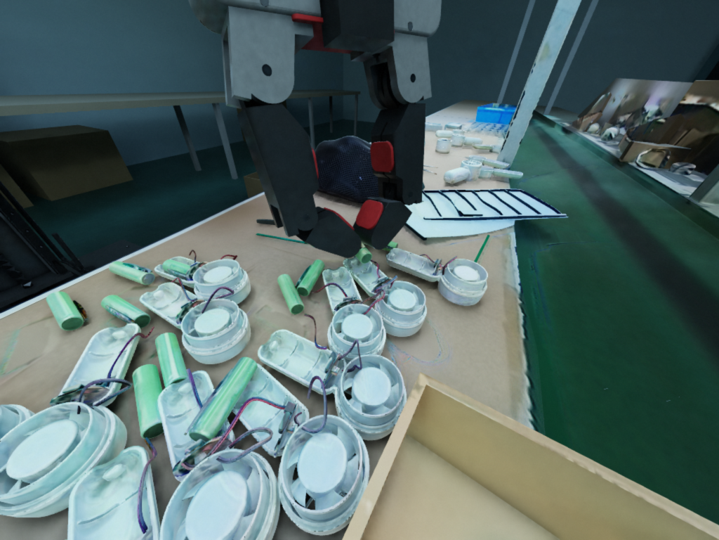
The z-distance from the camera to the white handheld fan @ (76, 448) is 12.2 cm.
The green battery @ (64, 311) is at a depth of 21.0 cm.
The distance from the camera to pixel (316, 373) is 18.3 cm.
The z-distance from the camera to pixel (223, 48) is 16.1 cm.
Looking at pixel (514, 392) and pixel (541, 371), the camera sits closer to pixel (514, 392).
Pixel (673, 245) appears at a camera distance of 46.2 cm.
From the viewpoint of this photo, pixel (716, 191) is 54.6 cm away.
